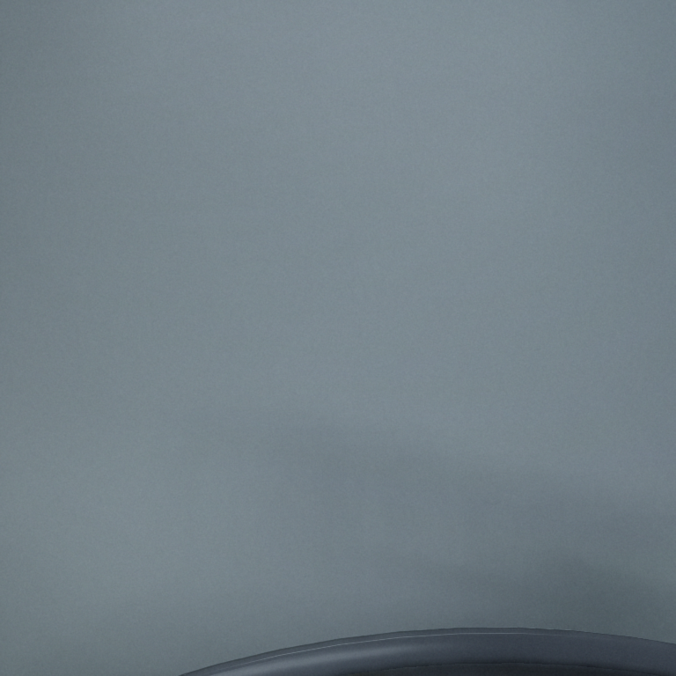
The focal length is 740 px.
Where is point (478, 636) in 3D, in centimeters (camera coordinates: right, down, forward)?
(1.3, 2.7, 6.7)

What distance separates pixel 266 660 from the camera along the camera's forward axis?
0.065m

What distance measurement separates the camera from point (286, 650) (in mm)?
65

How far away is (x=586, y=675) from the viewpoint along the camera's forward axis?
0.237 ft

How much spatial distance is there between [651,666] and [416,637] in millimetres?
21

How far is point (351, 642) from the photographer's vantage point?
0.066 meters

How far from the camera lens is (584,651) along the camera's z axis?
0.219 feet

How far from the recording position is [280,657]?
0.213 feet

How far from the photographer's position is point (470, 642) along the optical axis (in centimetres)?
6.6

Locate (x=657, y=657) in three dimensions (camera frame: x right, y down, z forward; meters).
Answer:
(0.029, 0.029, 0.067)

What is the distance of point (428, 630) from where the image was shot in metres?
0.067

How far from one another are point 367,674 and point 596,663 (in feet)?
0.068

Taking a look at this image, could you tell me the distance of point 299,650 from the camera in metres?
0.065

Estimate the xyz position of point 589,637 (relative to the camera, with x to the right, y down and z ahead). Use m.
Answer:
(0.023, 0.027, 0.067)

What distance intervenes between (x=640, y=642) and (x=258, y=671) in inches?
1.36
